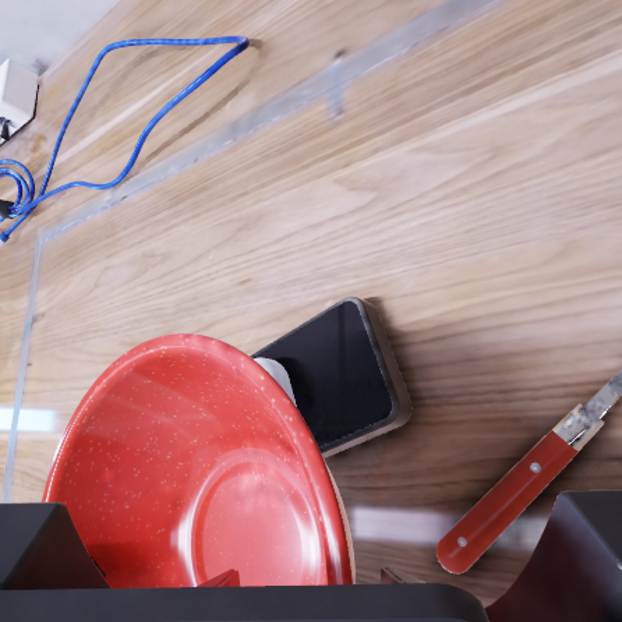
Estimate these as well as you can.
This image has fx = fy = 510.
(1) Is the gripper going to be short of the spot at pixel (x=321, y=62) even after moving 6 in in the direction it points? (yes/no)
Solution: yes
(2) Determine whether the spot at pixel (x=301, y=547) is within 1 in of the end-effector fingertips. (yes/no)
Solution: no
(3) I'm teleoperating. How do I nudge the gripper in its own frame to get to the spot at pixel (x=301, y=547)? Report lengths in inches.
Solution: 0.1 in to the left, 1.0 in down, 1.4 in forward
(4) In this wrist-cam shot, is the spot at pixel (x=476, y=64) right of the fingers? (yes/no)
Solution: yes
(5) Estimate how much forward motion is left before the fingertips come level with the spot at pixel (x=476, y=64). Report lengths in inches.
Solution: 8.9 in
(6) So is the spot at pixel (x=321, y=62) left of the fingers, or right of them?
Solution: right
